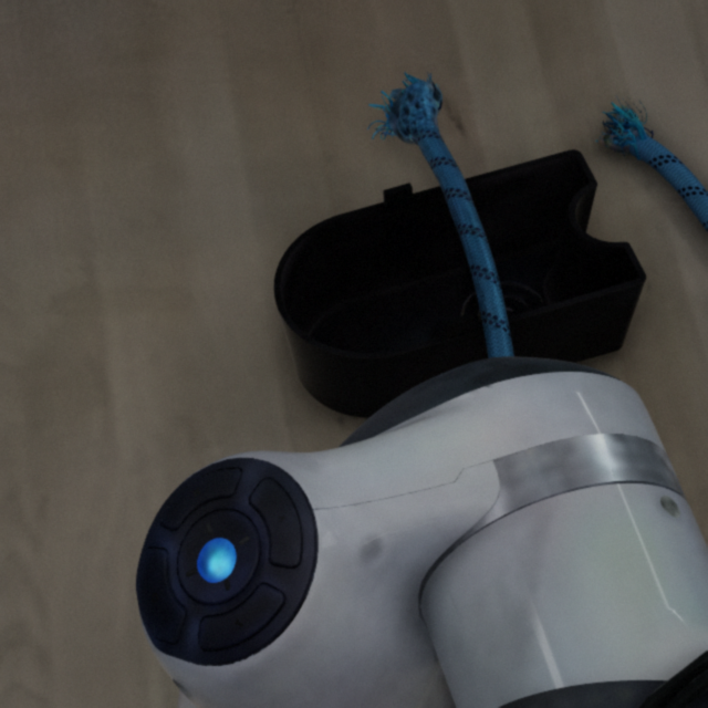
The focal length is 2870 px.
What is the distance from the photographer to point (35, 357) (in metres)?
1.460

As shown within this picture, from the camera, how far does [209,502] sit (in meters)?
0.922

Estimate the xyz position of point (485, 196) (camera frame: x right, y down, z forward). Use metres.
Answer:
(0.066, -0.080, 1.450)

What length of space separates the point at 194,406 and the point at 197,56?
0.811 feet

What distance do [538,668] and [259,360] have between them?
578 millimetres

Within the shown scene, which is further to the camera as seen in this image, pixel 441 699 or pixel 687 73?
pixel 687 73

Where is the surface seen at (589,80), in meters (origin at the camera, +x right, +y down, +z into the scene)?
(0.128, -0.149, 1.564)

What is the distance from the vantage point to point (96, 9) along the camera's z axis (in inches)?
63.76

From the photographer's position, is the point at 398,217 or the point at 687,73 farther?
the point at 687,73

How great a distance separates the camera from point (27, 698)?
4.365 feet

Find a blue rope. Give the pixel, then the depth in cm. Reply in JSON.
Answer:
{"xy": [418, 110], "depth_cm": 146.5}

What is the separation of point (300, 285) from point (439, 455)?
0.516m

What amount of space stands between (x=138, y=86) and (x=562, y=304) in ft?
1.038

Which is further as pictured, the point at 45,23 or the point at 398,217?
the point at 45,23

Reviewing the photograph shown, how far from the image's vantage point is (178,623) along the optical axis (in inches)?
35.95

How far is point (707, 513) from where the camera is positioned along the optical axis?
4.518 feet

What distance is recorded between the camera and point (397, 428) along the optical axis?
0.944 meters

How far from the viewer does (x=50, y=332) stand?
4.824 feet
